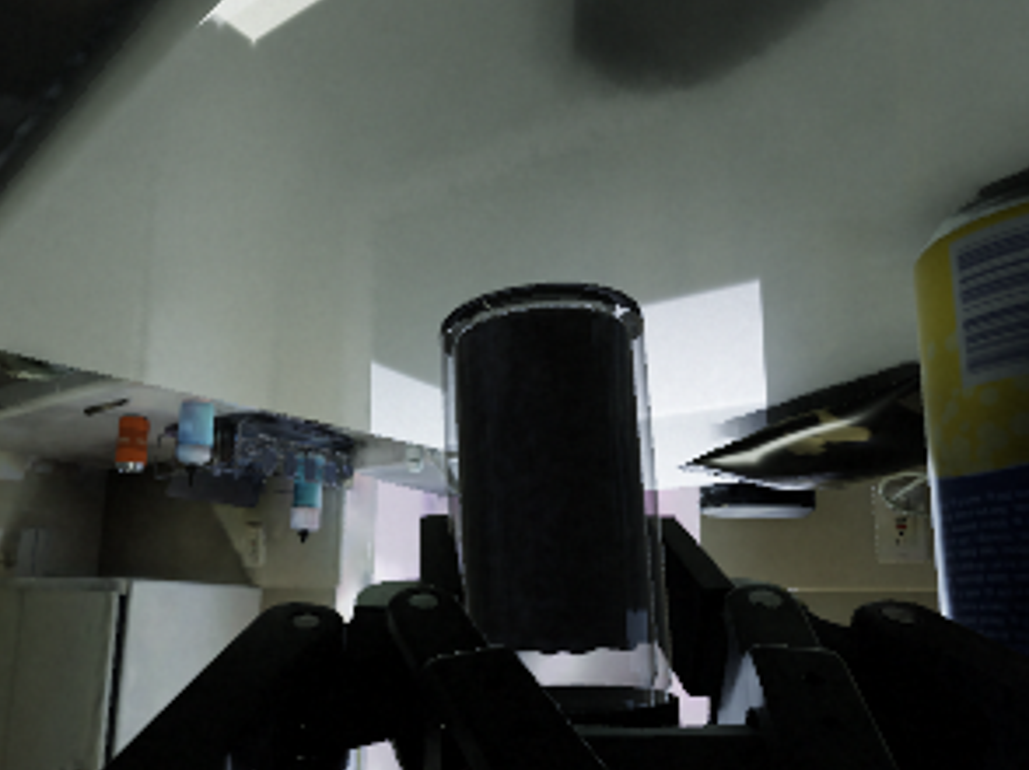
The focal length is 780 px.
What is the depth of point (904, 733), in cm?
12.1
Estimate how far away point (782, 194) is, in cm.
18.7
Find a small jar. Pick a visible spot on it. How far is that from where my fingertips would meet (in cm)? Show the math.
Where the fingertips would meet: pixel (544, 554), depth ~ 17.3 cm
Small jar: pixel (533, 383), depth ~ 14.3 cm
Forward = object depth - fingertip depth = 14.3 - 17.3 = -3.0 cm
Right of the fingertips ~ -0.6 cm
Down from the fingertips ~ -3.4 cm
Distance = sqrt(forward**2 + right**2 + down**2) = sqrt((-3.0)**2 + (-0.6)**2 + (-3.4)**2) = 4.6 cm
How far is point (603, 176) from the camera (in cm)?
18.1
